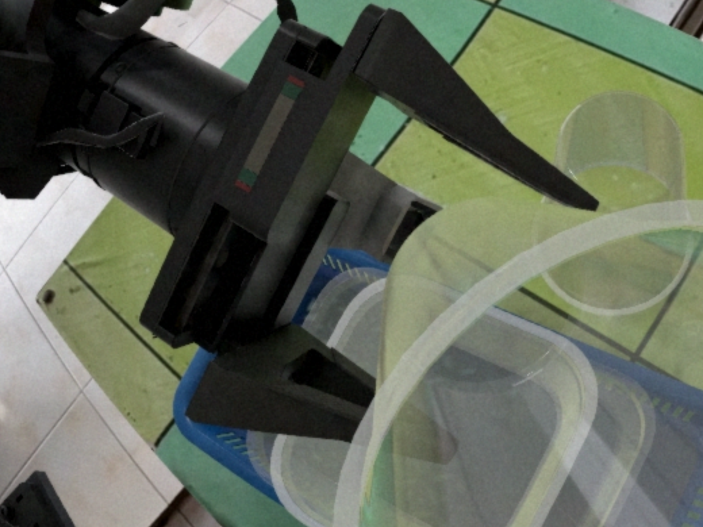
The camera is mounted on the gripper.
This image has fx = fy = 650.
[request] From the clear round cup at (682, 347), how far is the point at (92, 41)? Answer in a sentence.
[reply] Measured in 3D, the distance from the clear round cup at (682, 347) to the point at (92, 41) is 206 millimetres.
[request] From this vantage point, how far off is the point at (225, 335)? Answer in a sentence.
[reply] The distance between the lens and the point at (225, 335) is 200 millimetres.
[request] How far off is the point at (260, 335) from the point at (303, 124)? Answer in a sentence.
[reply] The straight-line distance between the point at (303, 124) and the point at (260, 335) is 80 millimetres.
